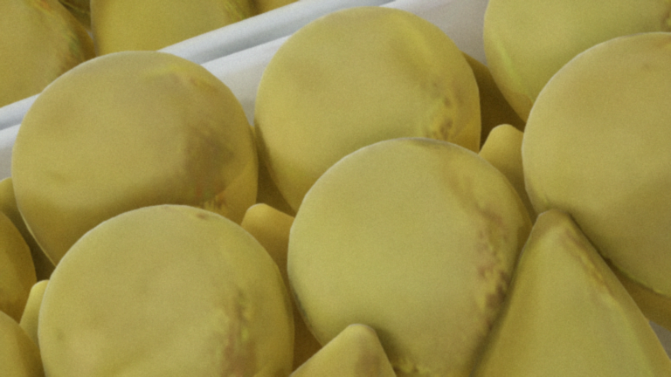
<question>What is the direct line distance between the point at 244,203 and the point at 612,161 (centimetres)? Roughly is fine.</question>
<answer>11</answer>
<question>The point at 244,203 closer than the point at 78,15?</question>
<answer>yep</answer>
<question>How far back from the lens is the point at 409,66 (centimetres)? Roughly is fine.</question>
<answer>46</answer>
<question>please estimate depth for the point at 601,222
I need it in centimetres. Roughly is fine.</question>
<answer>41</answer>
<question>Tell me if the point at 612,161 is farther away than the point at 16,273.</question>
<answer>nope</answer>
